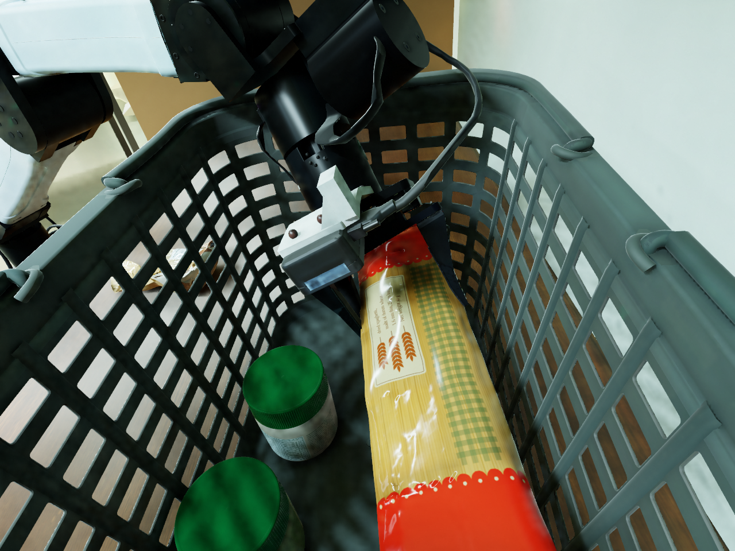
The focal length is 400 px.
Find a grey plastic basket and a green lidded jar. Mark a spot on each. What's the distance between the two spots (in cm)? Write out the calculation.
Grey plastic basket: pixel (336, 499), depth ≈ 33.2 cm
Green lidded jar: pixel (303, 438), depth ≈ 33.1 cm
Offset across the image ≈ 5.8 cm
Depth offset = 33.2 - 33.1 = 0.1 cm
Total distance = √(offset across the image² + depth offset²) = √(5.8² + 0.1²) = 5.8 cm
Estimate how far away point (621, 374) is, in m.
0.171
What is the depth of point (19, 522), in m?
0.171
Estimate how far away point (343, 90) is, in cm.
25.6
